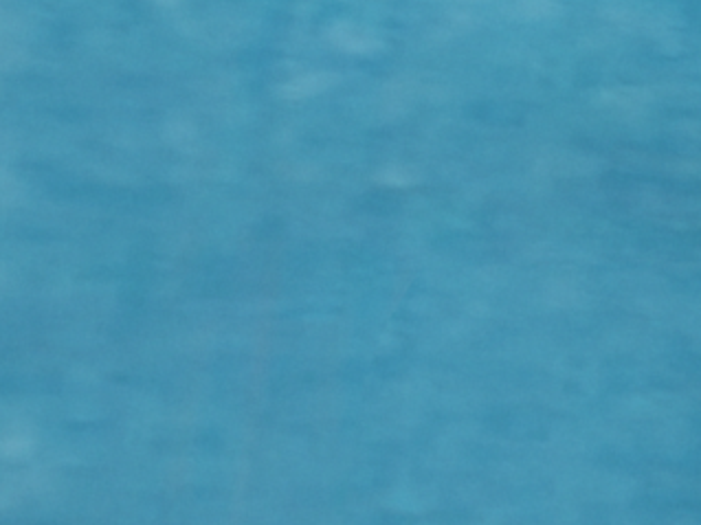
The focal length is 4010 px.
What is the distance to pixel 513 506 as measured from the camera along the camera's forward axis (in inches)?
27.48

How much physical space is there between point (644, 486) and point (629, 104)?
10.9 centimetres

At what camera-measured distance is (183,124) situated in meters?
0.79

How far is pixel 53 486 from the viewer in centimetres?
71.2

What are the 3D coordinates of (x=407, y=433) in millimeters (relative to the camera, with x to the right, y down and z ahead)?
(10, 30, 715)

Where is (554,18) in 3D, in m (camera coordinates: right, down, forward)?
(0.041, -0.049, 0.806)

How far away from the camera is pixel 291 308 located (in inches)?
29.29

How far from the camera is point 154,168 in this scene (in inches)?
30.71

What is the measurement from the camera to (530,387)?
721 millimetres

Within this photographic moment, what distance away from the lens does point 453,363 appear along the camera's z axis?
728 millimetres

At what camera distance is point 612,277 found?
2.437 feet

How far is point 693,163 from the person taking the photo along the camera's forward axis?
0.77m

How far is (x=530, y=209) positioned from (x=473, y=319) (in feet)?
0.11

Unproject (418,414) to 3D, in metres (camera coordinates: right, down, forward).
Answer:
(0.012, 0.027, 0.719)
